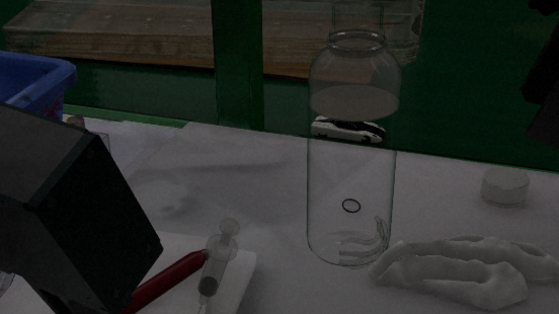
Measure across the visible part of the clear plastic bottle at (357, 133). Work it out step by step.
True size ≈ 6.1 cm
Endpoints: (307, 133), (397, 134)
Size in the image = √((397 - 307)² + (134 - 133)²) = 90 px
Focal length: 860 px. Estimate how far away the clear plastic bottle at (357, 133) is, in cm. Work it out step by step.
Depth = focal length × true size / size in the image = 860 × 6.1 / 90 = 58.3 cm
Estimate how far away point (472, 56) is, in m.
1.06
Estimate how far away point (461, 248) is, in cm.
61.5
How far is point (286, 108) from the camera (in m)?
0.95
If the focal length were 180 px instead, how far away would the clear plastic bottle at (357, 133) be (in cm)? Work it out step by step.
Depth = focal length × true size / size in the image = 180 × 6.1 / 90 = 12.2 cm
